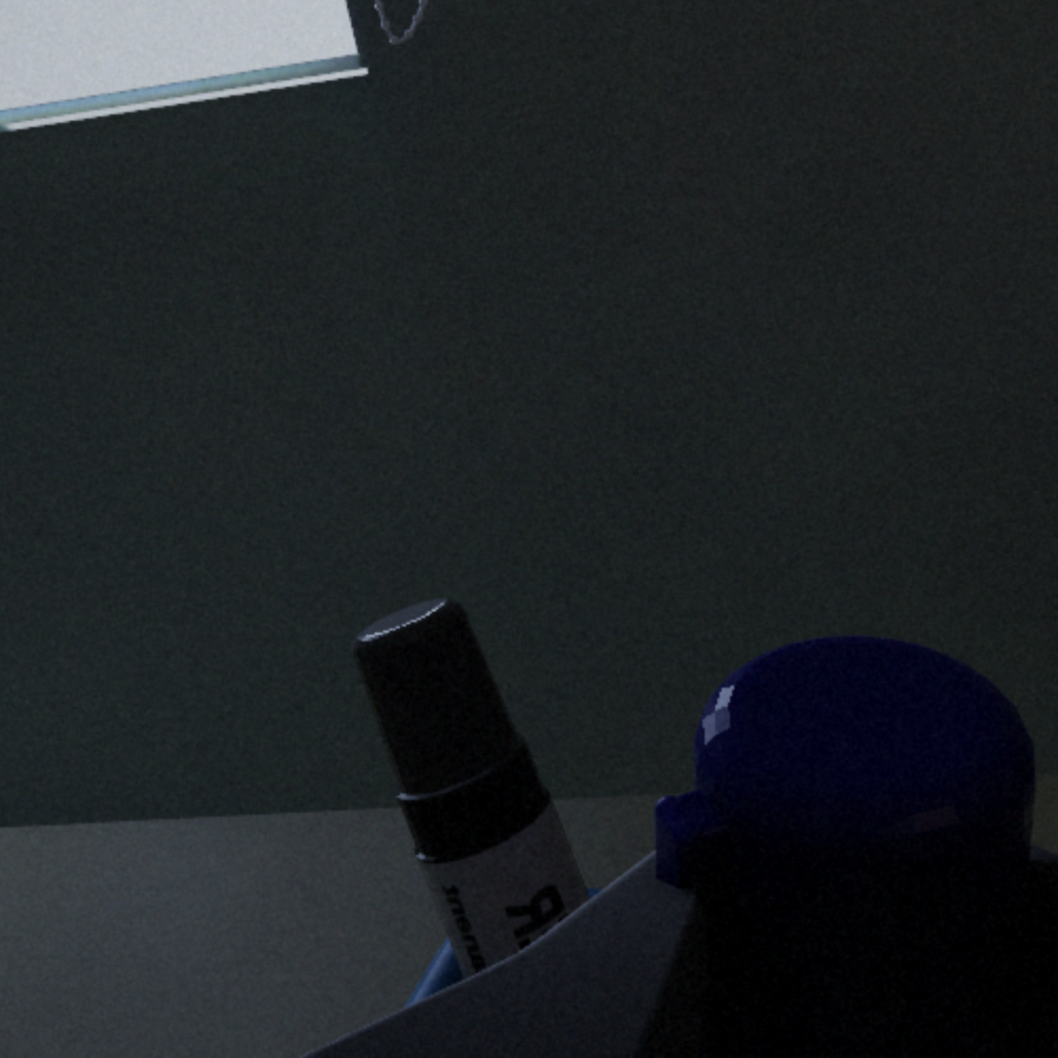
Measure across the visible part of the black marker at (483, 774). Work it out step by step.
Actual size ≈ 1.5 cm
Edges: (400, 807), (530, 756)
Size in the image = √((530 - 400)² + (807 - 756)²) = 140 px
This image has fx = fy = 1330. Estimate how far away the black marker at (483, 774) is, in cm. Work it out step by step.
Depth = focal length × actual size / size in the image = 1330 × 1.5 / 140 = 14.2 cm
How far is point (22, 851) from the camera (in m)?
0.371
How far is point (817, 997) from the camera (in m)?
0.070
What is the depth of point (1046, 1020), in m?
0.072
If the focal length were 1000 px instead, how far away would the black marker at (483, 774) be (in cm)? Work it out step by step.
Depth = focal length × actual size / size in the image = 1000 × 1.5 / 140 = 10.7 cm
